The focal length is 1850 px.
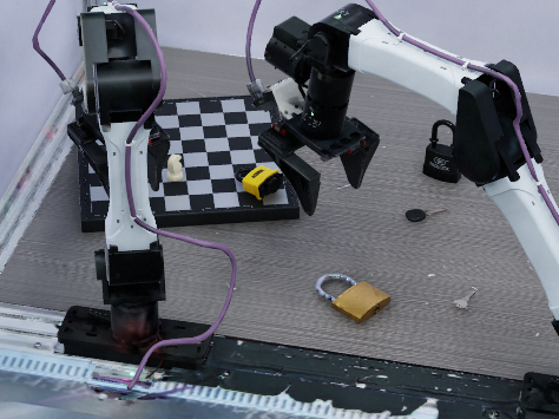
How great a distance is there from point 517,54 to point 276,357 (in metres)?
0.806

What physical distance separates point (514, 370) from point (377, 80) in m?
0.722

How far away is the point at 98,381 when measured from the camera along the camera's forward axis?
2.401 meters

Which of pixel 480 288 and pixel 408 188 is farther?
pixel 408 188

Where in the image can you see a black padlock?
(439, 163)

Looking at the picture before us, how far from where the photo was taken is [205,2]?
3058 mm

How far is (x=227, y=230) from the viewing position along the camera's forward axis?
2.666m

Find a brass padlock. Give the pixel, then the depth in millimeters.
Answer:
[360, 303], 2507 millimeters

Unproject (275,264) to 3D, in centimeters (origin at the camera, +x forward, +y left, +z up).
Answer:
(260.3, 0.6, -7.8)

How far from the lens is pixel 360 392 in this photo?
2.385 meters

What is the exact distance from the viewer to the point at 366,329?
98.05 inches

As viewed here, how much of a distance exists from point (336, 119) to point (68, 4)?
0.788 metres

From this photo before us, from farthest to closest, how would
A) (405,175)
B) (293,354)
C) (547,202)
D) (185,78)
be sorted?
(185,78)
(405,175)
(293,354)
(547,202)

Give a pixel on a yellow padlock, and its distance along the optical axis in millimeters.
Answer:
[255,179], 2687 millimeters

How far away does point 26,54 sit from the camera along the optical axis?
285.3cm

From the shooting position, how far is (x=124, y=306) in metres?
2.388

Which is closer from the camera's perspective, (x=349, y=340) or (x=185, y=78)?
(x=349, y=340)

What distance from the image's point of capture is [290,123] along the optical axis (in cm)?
244.5

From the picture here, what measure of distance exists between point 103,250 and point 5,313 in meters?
0.216

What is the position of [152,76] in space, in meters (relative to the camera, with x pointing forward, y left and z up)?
(2.216, 0.152, 0.160)
